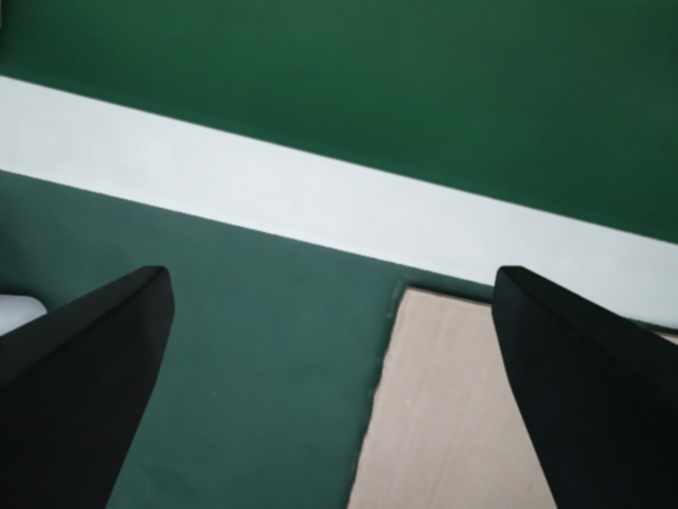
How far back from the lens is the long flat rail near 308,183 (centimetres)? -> 22.2 centimetres
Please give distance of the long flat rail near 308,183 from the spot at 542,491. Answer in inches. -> 8.3 inches
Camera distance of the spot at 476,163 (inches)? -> 8.7 inches
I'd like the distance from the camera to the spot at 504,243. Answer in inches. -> 9.1 inches
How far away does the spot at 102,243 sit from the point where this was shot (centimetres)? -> 23.4 centimetres
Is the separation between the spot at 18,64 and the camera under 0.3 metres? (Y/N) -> Y
